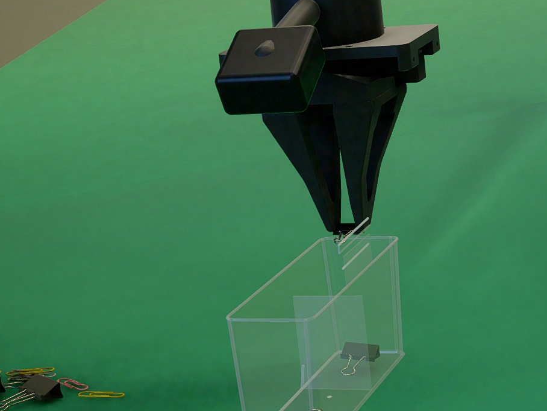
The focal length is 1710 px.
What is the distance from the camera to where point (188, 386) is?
3.050ft

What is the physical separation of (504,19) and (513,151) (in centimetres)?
83.3

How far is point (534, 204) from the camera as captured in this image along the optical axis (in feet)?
4.072

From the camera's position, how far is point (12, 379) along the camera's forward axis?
38.21 inches

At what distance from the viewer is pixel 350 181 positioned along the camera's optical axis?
0.882 m

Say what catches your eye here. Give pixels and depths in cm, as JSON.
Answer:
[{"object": "dark grey-brown binder clip", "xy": [44, 386], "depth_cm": 93.4}, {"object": "clear plastic organizer", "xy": [285, 382], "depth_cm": 80.8}]

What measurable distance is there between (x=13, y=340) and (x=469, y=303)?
279 mm

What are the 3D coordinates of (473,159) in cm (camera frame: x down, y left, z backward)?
(-3.8, -16.5, -141.4)

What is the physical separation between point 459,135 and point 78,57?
0.925m

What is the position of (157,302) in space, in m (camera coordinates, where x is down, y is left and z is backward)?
(0.062, 0.074, -1.098)

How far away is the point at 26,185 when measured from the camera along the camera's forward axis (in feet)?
4.959

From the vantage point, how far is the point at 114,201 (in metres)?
1.409

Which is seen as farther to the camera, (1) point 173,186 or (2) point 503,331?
(1) point 173,186

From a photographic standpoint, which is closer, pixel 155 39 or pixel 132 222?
pixel 132 222

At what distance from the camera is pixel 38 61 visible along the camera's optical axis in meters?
2.328

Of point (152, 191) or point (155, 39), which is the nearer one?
point (152, 191)

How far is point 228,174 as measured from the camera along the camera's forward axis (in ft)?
4.797

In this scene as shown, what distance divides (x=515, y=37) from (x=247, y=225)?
2.868 feet
